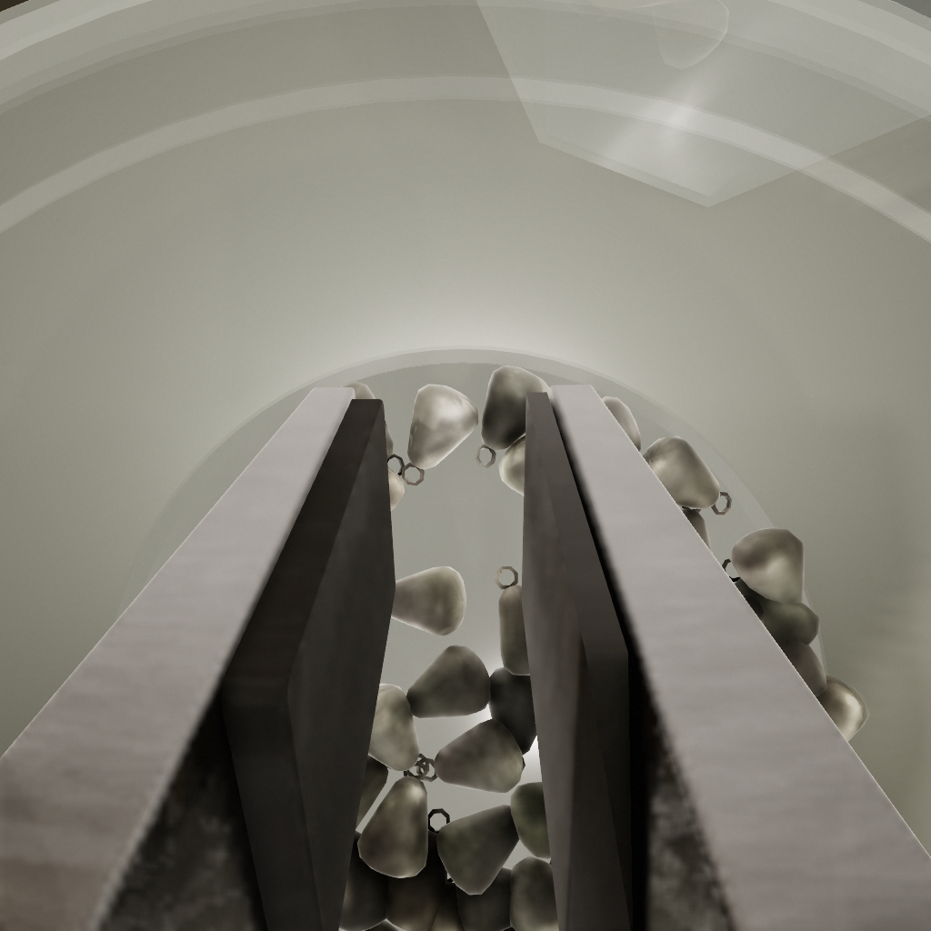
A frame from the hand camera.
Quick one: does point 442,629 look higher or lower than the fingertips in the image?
lower

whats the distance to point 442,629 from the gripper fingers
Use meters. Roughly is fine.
0.02 meters

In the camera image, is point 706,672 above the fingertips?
no

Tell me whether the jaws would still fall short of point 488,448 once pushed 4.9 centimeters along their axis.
no

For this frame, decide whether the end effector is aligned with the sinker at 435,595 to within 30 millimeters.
yes

